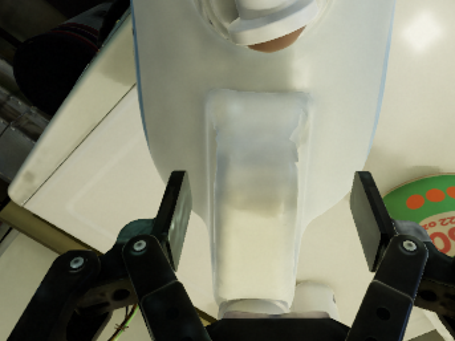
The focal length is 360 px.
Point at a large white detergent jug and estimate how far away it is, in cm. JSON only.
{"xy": [239, 73], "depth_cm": 17.6}
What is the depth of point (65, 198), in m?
0.49
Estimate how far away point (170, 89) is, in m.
0.20
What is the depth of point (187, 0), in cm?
16.3
